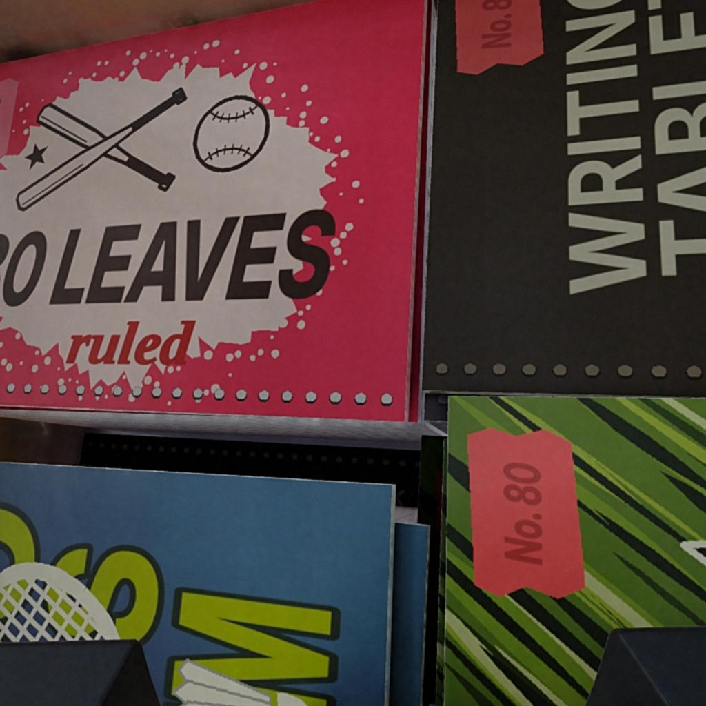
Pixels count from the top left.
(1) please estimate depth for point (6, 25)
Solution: 21.7 cm
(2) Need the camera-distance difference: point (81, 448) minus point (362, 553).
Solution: 15.1 cm
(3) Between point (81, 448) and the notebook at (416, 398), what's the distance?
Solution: 22.6 cm
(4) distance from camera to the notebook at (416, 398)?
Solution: 15.5 cm
